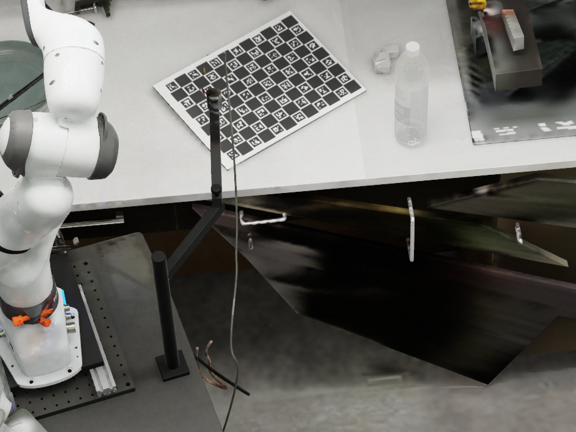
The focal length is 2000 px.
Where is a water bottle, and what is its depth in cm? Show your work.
Position in the image: (408, 117)
Edges: (394, 98), (428, 99)
Size in pixels = √((428 − 394)² + (99 − 98)²) = 34 px
Physical size ≈ 7.2 cm
Depth = focal length × physical size ÷ size in pixels = 2000 × 7.2 ÷ 34 = 423.5 cm
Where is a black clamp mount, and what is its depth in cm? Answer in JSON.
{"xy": [103, 3], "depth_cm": 470.0}
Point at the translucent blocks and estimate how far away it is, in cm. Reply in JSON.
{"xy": [382, 59], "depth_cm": 454.4}
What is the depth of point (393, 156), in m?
4.392
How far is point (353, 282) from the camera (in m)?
4.649
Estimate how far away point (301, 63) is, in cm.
456.0
